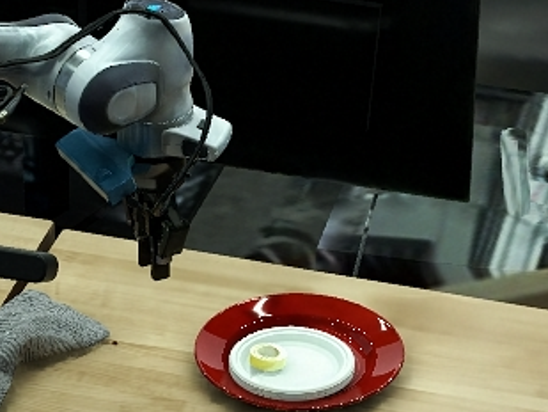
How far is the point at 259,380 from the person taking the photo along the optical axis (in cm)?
440.1

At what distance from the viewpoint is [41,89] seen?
4104 millimetres

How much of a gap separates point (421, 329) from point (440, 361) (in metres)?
0.08

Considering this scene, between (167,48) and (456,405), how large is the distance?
622 mm

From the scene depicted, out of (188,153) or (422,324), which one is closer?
(188,153)

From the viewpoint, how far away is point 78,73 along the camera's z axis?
4062mm

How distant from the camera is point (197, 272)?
4650 mm

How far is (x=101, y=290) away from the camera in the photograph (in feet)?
15.12

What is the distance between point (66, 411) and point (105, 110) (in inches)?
18.88

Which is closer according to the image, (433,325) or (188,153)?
(188,153)

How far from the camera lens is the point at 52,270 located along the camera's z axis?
11.943 feet

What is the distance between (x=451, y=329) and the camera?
4.54m

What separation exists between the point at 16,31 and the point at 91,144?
6.73 inches

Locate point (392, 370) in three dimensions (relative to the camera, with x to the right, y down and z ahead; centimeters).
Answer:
(14.6, 20.2, 441.9)

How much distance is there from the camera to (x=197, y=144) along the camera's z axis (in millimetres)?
4152

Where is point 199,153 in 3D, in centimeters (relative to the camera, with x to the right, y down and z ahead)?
(-8.6, -6.1, 415.8)
